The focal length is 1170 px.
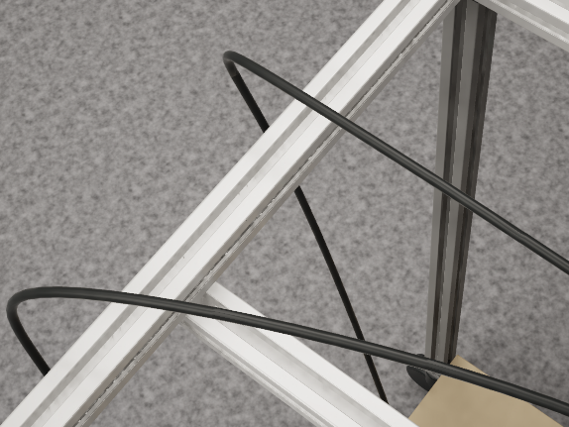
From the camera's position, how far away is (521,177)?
3.901 feet

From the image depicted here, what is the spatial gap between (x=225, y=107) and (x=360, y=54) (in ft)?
2.497

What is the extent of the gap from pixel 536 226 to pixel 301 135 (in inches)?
28.48

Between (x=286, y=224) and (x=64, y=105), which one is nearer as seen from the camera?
(x=286, y=224)

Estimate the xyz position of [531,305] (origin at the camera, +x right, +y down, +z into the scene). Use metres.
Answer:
(0.238, 0.089, 1.124)

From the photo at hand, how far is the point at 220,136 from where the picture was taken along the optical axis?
1243 millimetres

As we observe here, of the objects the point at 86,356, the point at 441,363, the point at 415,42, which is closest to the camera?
the point at 441,363

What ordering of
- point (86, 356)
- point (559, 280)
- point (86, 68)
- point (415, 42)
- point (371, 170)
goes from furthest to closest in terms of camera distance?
1. point (86, 68)
2. point (371, 170)
3. point (559, 280)
4. point (415, 42)
5. point (86, 356)

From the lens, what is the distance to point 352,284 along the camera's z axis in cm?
115.1

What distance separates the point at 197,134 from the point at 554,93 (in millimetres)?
380

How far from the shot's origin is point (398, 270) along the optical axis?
3.784 feet

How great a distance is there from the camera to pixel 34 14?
52.78 inches

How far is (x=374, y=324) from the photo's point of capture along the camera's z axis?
1.130 meters

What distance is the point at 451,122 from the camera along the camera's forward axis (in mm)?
673

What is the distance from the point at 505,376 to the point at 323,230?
0.764 ft

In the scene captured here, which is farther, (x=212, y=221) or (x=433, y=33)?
(x=433, y=33)

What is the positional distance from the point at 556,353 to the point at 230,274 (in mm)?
326

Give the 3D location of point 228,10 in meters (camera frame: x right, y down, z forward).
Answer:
(-0.063, -0.230, 1.319)

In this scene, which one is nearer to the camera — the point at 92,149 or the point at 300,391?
the point at 300,391

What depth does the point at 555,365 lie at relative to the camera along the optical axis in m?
1.095

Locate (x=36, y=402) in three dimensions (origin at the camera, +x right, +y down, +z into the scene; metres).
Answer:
(-0.093, 0.071, 0.439)

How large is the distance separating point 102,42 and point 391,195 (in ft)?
1.243

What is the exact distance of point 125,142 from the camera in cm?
125.0
